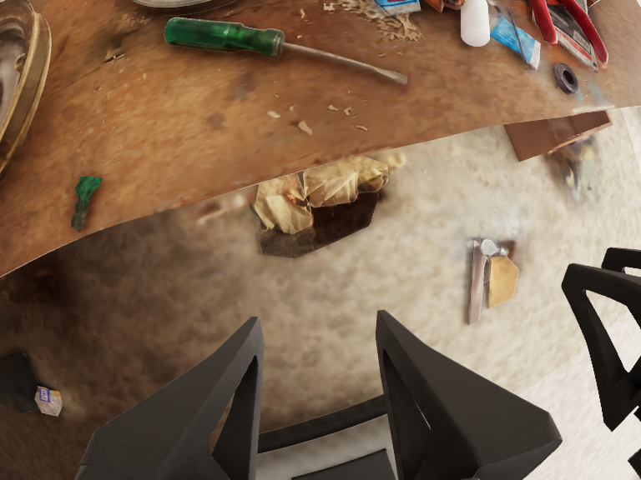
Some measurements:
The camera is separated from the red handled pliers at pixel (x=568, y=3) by 22.9 cm.
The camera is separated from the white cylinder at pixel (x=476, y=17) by 21.1 cm.
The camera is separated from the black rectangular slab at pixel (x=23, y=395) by 61.1 cm.
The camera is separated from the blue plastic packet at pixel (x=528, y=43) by 23.5 cm.
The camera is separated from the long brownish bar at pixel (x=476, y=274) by 74.4 cm.
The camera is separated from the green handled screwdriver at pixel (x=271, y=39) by 19.8 cm.
